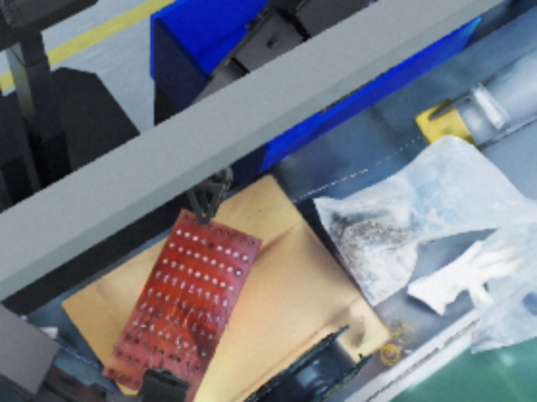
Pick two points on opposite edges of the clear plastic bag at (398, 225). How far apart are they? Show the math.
Actual size ≈ 31.7 cm
Endpoints: (341, 253), (502, 175)
Size in pixels = √((502 − 341)² + (253 − 175)²) = 179 px
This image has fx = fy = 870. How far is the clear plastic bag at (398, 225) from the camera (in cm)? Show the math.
Distance = focal length × actual size / size in pixels = 870 × 31.7 / 179 = 154.1 cm
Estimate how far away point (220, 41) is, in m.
2.074
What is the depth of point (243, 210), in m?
1.541
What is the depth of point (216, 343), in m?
1.414
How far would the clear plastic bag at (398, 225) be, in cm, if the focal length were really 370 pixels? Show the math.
Distance = focal length × actual size / size in pixels = 370 × 31.7 / 179 = 65.5 cm
